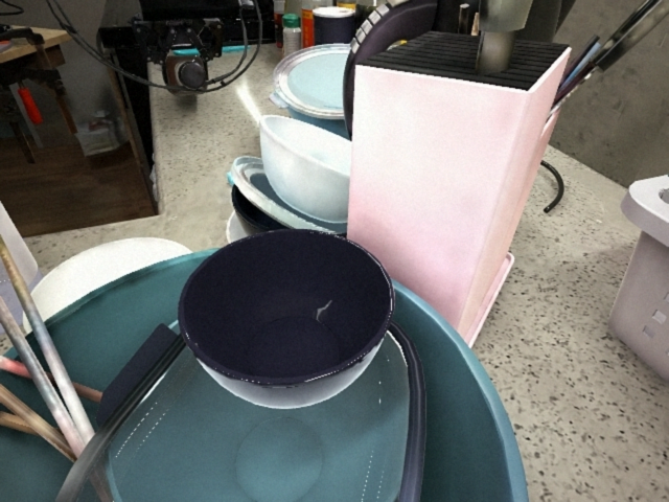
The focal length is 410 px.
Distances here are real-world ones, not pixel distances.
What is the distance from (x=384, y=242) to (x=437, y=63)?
0.347ft

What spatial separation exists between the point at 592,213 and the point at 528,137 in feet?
1.267

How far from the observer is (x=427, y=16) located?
39.8 centimetres

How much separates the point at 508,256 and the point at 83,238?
47.2 centimetres

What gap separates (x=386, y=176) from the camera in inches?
9.24

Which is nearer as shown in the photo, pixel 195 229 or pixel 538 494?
pixel 538 494

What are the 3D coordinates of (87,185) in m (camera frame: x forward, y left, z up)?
(2.206, 1.323, 0.350)

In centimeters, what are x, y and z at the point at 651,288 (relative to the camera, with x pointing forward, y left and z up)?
(32.5, -25.0, -2.9)

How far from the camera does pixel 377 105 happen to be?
0.704ft

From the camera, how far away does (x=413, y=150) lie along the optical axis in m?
0.216

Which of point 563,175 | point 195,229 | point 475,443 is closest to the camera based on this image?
point 475,443

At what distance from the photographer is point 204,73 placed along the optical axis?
0.642 meters

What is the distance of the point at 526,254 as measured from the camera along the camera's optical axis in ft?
1.506

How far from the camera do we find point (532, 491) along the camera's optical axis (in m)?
0.270

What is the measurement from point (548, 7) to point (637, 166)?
0.303 meters

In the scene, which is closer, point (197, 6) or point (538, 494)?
point (538, 494)

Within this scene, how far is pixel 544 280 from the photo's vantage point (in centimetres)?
42.6
